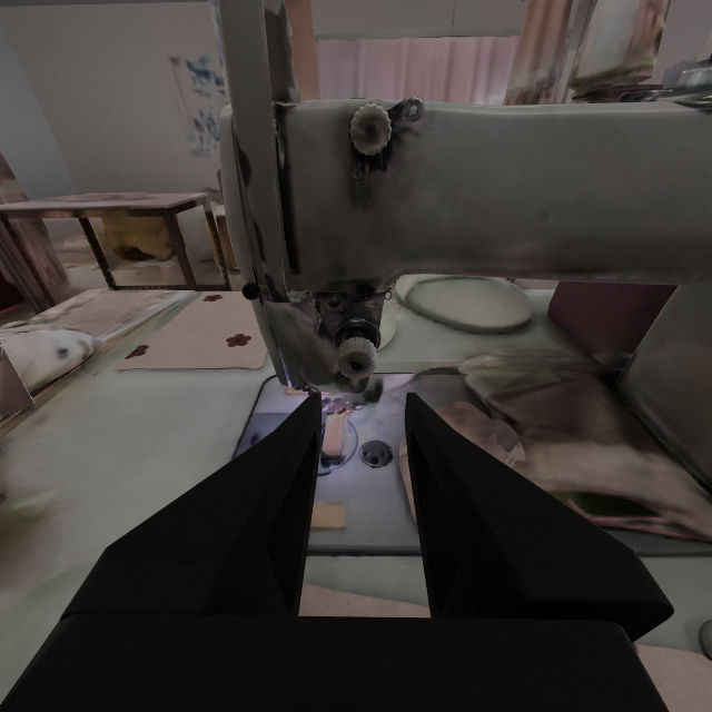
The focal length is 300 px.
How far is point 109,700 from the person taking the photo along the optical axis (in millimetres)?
32

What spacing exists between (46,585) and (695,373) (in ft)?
1.453

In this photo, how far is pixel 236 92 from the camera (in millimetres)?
87

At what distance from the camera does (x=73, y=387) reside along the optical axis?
12.47 inches

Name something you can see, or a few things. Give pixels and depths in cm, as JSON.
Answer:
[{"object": "sewing machine tension knob", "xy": [349, 358], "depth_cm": 13.4}, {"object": "pink flower print fabric", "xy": [198, 333], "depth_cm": 40.5}, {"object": "brownish-pink cloth pouch", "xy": [626, 461], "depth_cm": 20.5}]

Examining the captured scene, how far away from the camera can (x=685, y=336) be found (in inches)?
9.01

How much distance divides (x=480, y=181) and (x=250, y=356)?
0.994 ft

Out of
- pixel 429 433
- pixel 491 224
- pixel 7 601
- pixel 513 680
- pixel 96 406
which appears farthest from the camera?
pixel 96 406

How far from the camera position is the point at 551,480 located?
19.9cm

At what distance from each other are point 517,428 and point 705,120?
190 millimetres

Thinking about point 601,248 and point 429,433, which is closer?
point 429,433

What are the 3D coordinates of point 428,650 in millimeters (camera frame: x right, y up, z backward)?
(8, -33, -34)

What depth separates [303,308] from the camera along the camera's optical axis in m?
0.154

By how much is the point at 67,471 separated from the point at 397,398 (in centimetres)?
27.4

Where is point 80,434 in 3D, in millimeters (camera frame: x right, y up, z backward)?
(-240, -68, -263)

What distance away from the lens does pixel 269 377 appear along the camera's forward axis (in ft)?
1.067

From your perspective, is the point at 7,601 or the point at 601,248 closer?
the point at 601,248

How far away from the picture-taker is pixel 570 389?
261 mm
